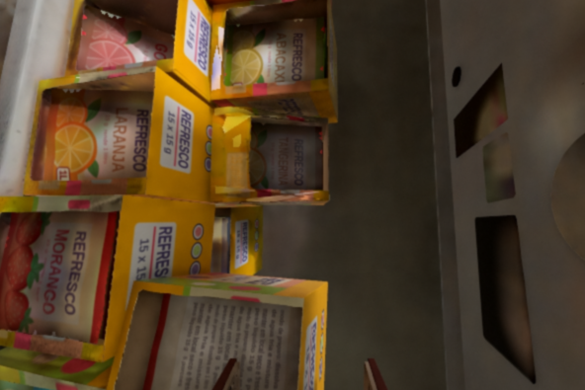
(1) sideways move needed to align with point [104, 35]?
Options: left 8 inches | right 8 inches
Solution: left 8 inches
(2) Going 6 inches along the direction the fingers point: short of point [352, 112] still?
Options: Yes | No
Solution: Yes
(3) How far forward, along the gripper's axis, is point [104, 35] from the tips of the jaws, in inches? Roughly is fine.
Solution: 4 inches
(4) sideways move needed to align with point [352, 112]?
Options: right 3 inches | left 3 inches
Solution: right 3 inches
